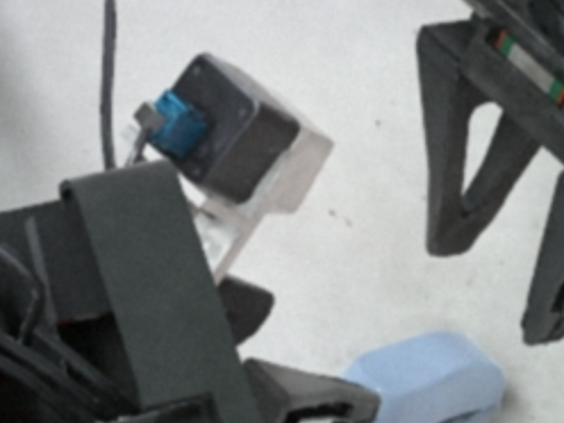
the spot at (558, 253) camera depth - 5.8 feet
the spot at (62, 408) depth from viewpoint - 4.6 feet
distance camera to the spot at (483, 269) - 6.4 feet
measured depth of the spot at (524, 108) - 5.8 feet
